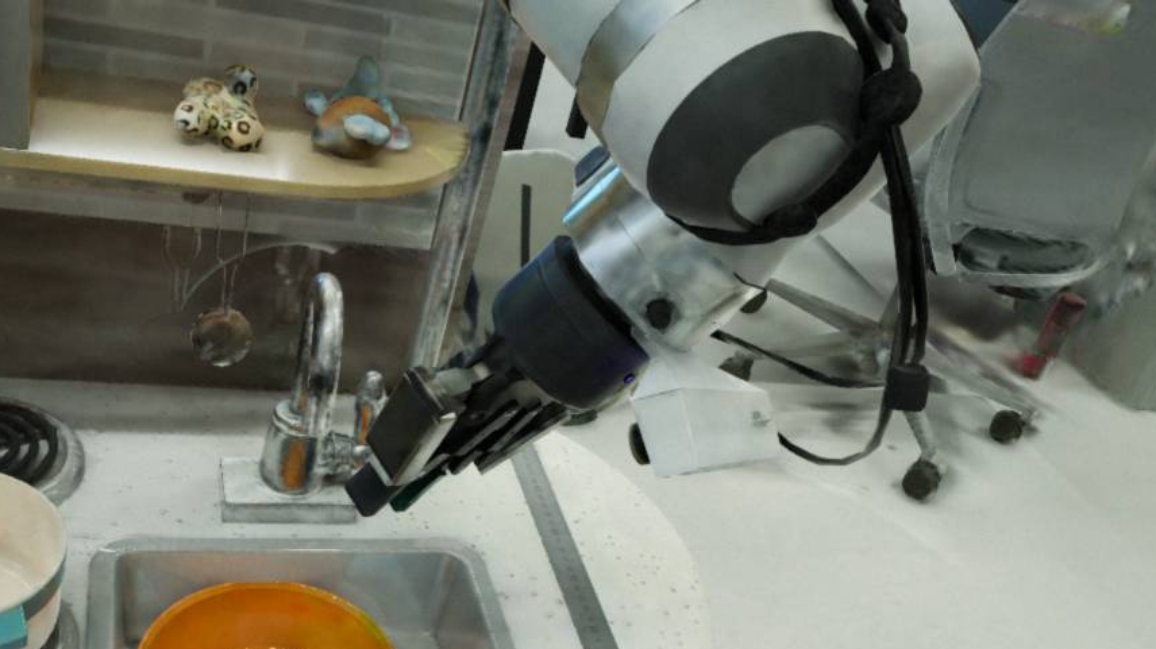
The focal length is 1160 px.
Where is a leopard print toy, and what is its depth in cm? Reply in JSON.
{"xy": [193, 115], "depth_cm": 63.2}
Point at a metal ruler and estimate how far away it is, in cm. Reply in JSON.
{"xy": [565, 570], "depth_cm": 81.2}
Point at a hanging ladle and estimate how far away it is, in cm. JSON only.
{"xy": [231, 333], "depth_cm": 79.8}
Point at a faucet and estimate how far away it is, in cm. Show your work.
Pixel: (322, 363)
Opposite edges: (307, 435), (331, 273)
Size in pixels = sqrt((331 - 307)**2 + (435 - 273)**2) = 164 px
Real size ~ 9.5 cm
Distance from the camera = focal length * real size / size in pixels = 1160 * 9.5 / 164 = 67.2 cm
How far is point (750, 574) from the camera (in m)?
1.83
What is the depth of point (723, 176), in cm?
39.7
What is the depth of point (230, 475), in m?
0.78
